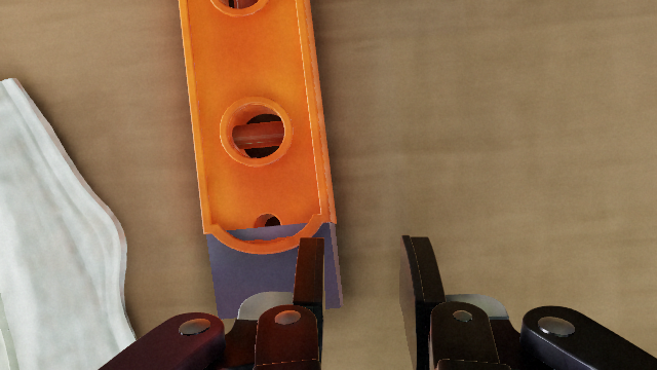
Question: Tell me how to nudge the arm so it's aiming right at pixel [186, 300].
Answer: Left: 0.060 m, down: 0.036 m.

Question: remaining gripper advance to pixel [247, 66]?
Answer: 0.064 m.

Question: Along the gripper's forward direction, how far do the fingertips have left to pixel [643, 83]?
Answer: 0.077 m.

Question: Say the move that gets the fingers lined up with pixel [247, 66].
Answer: Left: 0.037 m, up: 0.044 m.

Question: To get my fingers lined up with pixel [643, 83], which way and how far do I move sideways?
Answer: Right: 0.104 m.

